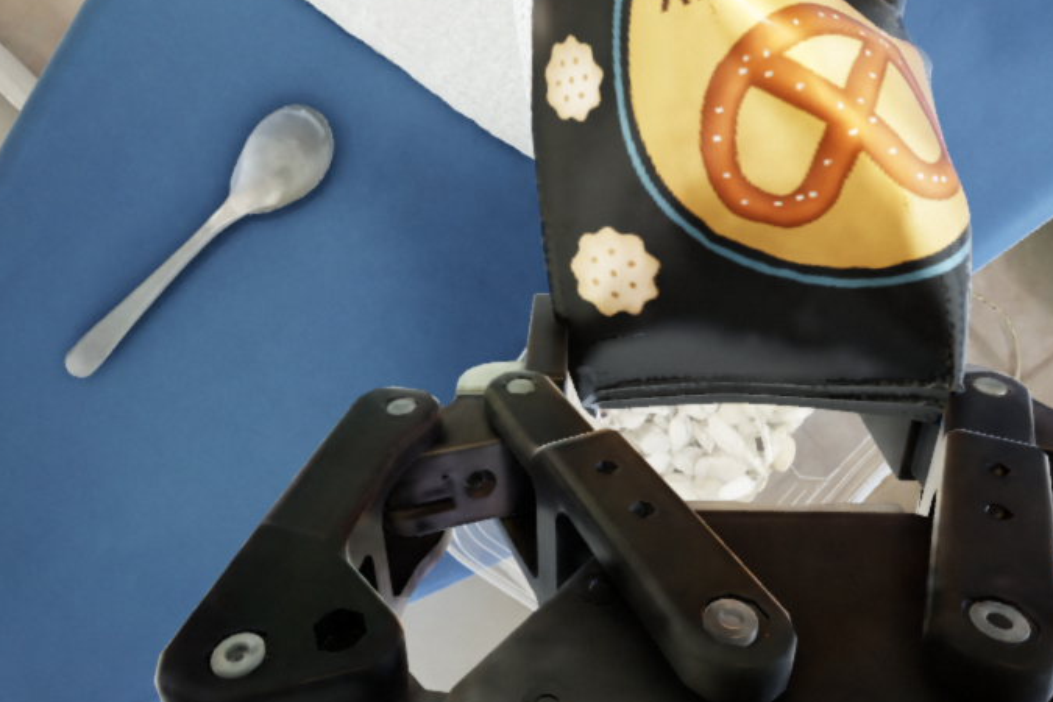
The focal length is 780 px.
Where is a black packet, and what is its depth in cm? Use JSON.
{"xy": [780, 106], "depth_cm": 11.5}
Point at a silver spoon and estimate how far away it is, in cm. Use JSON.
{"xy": [290, 159], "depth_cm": 33.8}
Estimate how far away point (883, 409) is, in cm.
13.0
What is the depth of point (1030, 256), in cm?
125.7
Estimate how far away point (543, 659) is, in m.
0.079
